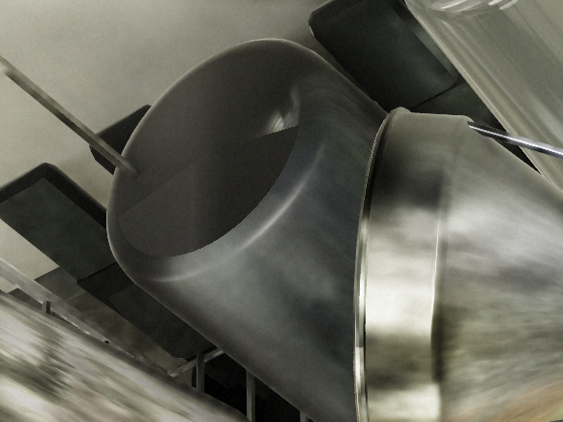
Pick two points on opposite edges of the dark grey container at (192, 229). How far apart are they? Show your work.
Real span ≈ 8.2 cm
Opposite edges: (151, 296), (330, 63)
Span in pixels = √((330 − 151)² + (296 − 63)²) = 294 px
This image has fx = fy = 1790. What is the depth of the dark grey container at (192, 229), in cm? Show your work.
Distance from the camera = focal length × real span ÷ span in pixels = 1790 × 8.2 ÷ 294 = 49.9 cm
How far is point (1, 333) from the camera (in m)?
0.473
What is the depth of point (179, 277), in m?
0.493
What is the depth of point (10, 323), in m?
0.478
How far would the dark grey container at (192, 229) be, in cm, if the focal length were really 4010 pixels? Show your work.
Distance from the camera = focal length × real span ÷ span in pixels = 4010 × 8.2 ÷ 294 = 111.8 cm
